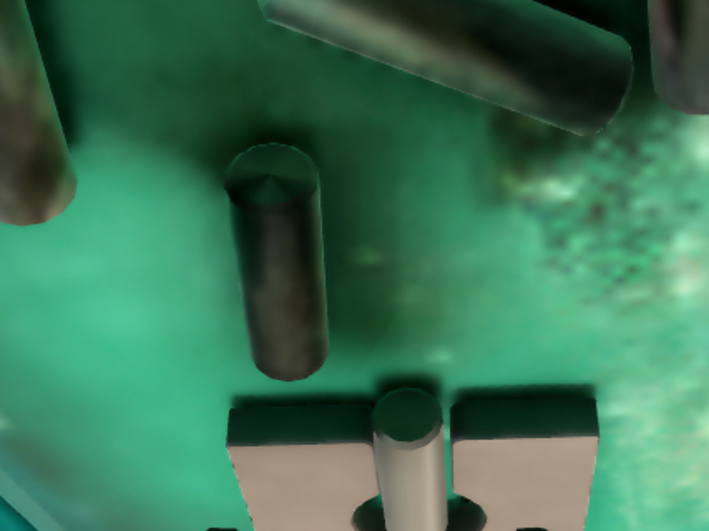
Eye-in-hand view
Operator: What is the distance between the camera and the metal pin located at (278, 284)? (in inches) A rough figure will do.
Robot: I'd estimate 5 inches.
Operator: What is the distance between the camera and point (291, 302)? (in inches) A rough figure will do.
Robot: I'd estimate 5 inches.
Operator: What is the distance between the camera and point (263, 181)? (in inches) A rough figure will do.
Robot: I'd estimate 5 inches.
